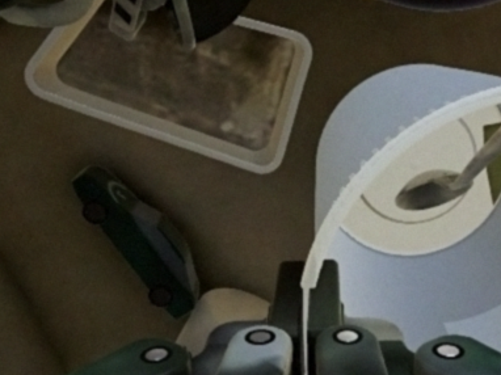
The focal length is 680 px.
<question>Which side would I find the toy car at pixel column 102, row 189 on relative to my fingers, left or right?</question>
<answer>left</answer>
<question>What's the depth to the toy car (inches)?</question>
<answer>10.4</answer>
